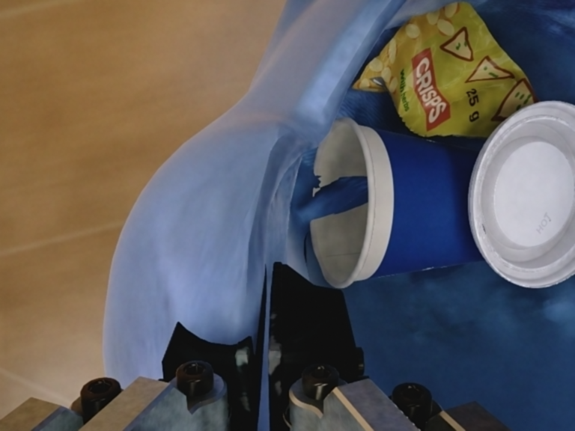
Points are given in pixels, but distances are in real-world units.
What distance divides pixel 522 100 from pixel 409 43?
0.066m

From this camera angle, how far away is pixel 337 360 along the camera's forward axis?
0.308ft

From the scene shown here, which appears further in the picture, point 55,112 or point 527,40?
point 55,112

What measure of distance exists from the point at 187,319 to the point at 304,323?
2.0 centimetres

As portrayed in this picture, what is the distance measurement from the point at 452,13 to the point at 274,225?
0.184 meters

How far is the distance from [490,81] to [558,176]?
5.9 cm

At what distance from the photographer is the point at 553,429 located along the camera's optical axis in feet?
0.816

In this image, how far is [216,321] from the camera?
0.321 ft

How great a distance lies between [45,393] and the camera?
1.344ft

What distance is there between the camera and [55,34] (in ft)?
1.166

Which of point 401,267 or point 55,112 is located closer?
point 401,267

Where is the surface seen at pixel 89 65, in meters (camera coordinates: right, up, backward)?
(-0.120, 0.091, -0.362)

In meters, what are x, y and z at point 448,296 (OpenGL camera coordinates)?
(0.094, -0.047, -0.349)

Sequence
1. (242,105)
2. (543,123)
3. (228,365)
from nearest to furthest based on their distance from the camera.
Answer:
(228,365) → (242,105) → (543,123)

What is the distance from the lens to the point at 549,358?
0.937 feet

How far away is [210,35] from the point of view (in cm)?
36.6

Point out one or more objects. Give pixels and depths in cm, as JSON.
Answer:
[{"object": "crumpled yellow wrapper", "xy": [442, 63], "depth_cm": 30.6}, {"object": "blue paper cup", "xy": [417, 206], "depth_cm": 28.0}]

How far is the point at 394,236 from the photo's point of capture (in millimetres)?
279
